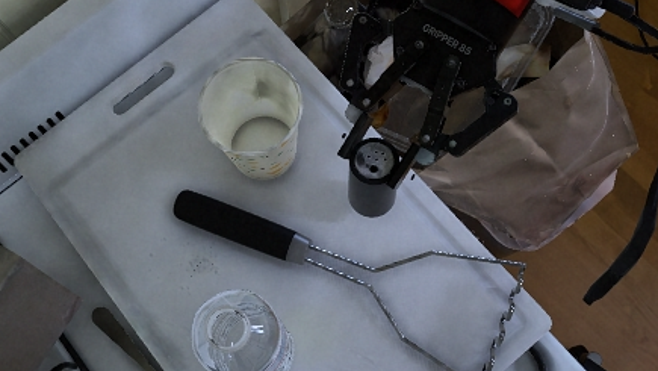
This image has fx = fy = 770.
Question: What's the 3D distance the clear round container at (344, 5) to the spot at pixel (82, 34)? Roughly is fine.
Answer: 33 centimeters

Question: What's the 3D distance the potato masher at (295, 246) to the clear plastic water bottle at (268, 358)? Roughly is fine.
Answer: 17 centimeters

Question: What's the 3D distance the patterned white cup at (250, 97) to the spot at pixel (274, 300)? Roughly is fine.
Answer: 18 centimeters

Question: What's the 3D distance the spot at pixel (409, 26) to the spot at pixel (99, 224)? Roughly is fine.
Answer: 35 centimeters

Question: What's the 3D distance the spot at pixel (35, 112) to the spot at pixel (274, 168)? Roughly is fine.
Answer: 25 centimeters

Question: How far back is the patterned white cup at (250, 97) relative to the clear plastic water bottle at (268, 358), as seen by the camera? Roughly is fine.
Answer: 17 centimeters

